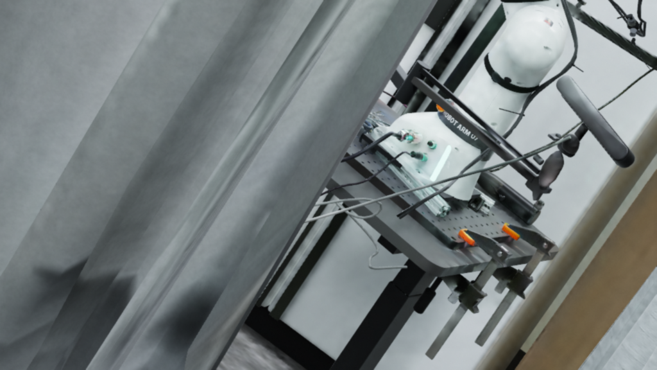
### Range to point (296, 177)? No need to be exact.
2.5m

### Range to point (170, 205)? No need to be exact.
2.5m

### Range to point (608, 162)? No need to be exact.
5.4m

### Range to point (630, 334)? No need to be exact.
4.1m

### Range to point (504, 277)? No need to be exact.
4.3m

